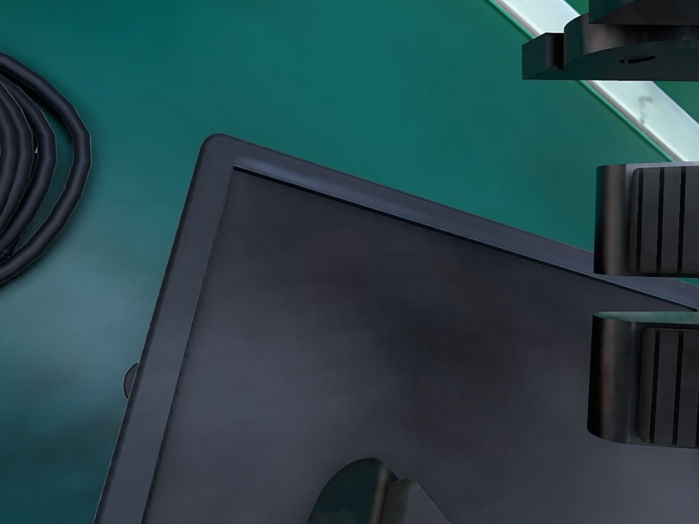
### Distance to the surface at 140,51 exceeds distance to the surface at 167,452 by how much?
1: 58.0 centimeters
2: 14.7 centimeters
3: 115.4 centimeters
4: 29.2 centimeters
2: 14.7 centimeters

### Tell me whether the surface at 78,28 is closer to the camera than the surface at 336,319.
1: Yes
2: No
2: No

### Is the surface at 48,251 nearer the camera than the surface at 629,200 is?
1: Yes
2: No
2: No

### Now find how far the surface at 629,200 is from the surface at 336,319.
1: 6.9 centimeters
2: 11.1 centimeters
1: 6.9 centimeters

### distance from camera to the surface at 26,460?
1: 43.6 centimeters
2: 21.5 centimeters
2: 21.5 centimeters

### So how far is the surface at 167,452 from the surface at 140,51?
1: 14.1 centimeters
2: 6.6 centimeters
3: 20.5 centimeters
4: 9.6 centimeters
3: 20.5 centimeters

